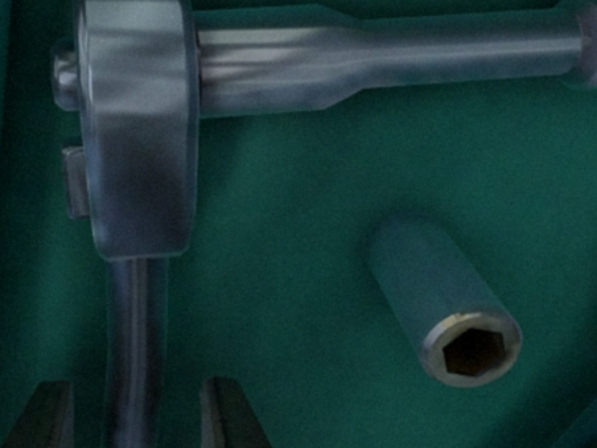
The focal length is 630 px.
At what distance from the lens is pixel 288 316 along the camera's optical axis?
106 millimetres

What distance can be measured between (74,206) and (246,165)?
2.7 cm

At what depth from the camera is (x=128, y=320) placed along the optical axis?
3.12 inches

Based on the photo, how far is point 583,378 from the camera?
126 millimetres

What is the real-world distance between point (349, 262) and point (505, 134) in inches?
1.13

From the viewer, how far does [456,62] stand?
0.07 metres

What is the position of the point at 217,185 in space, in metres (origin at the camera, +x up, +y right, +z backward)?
(0.006, -0.012, -0.091)

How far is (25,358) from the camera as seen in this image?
0.328 ft

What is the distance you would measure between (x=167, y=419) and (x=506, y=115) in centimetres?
7.3

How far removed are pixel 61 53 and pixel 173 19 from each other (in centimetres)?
1.4

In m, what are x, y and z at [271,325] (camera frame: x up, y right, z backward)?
(-0.016, -0.005, -0.106)

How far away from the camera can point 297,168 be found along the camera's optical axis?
0.302ft

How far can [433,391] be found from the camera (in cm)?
12.1

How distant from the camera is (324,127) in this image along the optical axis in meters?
0.09
